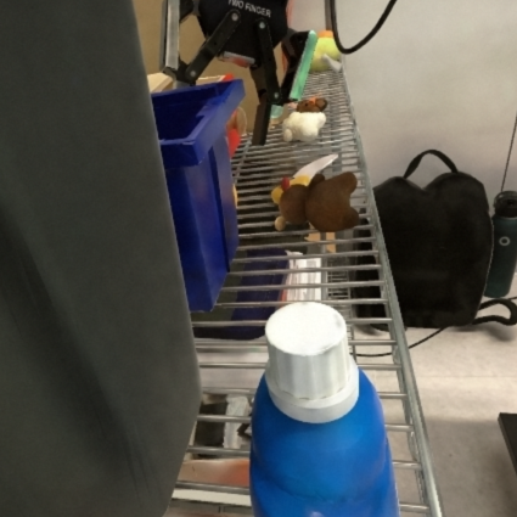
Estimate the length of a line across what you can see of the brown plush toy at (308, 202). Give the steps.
True span ≈ 6.1 cm
Edge pixels: (278, 204), (350, 201)
Span in pixels = √((350 - 278)² + (204 - 201)²) = 72 px
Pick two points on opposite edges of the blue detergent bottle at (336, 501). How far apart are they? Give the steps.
True span ≈ 4.0 cm
Edge pixels: (251, 509), (397, 496)
Span in pixels = √((397 - 251)² + (509 - 496)²) = 147 px
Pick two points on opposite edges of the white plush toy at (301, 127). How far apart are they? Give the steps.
True span ≈ 5.3 cm
Edge pixels: (282, 127), (322, 127)
Span in pixels = 322 - 282 = 40 px
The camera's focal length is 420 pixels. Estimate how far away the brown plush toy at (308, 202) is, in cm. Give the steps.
Distance from the camera = focal length · true span / span in pixels = 420 · 6.1 / 72 = 35.6 cm
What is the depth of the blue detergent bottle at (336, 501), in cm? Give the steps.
Distance from the camera = focal length · true span / span in pixels = 420 · 4.0 / 147 = 11.4 cm
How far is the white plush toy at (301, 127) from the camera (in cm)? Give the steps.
Distance from the camera = focal length · true span / span in pixels = 420 · 5.3 / 40 = 55.6 cm
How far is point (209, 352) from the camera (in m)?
0.88
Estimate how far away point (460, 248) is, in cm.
109.8
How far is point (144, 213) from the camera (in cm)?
15.8
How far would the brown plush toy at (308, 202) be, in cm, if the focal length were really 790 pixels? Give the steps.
Distance from the camera = focal length · true span / span in pixels = 790 · 6.1 / 72 = 66.9 cm
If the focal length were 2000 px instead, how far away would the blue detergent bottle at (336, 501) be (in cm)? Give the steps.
Distance from the camera = focal length · true span / span in pixels = 2000 · 4.0 / 147 = 54.4 cm
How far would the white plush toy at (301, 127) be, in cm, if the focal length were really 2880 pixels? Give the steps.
Distance from the camera = focal length · true span / span in pixels = 2880 · 5.3 / 40 = 381.6 cm
